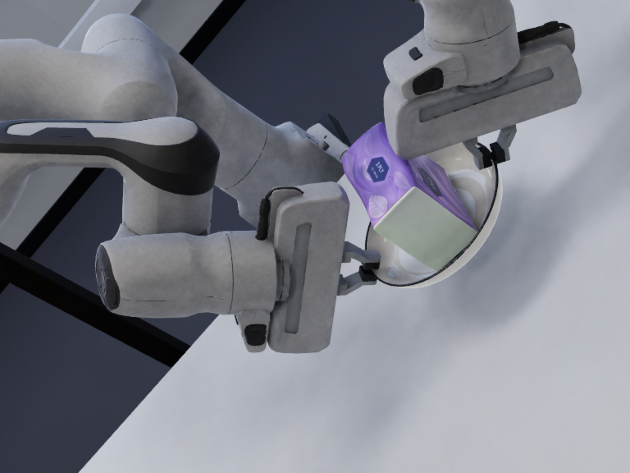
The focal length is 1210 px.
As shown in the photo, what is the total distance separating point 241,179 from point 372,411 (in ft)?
1.37

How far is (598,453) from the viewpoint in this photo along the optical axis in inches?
42.41

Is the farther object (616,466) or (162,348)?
(162,348)

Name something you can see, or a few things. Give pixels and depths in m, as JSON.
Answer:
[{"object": "purple tissue pack", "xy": [417, 223], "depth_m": 1.213}]

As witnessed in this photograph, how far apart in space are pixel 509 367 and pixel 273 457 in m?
0.36

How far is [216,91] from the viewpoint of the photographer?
5.226 ft

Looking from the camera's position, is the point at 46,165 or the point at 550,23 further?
the point at 46,165

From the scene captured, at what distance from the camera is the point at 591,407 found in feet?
3.64

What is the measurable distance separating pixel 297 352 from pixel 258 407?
210 millimetres

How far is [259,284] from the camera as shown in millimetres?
1238

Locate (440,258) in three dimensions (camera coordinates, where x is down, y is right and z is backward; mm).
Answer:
(22, 129, -1243)

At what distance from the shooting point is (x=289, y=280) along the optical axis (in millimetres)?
1261

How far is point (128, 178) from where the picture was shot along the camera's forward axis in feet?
4.13

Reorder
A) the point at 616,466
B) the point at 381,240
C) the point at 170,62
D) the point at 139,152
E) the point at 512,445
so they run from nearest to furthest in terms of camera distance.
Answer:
the point at 616,466
the point at 512,445
the point at 139,152
the point at 381,240
the point at 170,62

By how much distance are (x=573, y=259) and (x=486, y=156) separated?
0.454 ft

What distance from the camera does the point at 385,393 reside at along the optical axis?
1.34 m

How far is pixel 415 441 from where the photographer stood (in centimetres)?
126.5

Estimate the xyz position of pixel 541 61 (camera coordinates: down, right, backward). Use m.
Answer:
(-0.173, 0.224, -1.195)
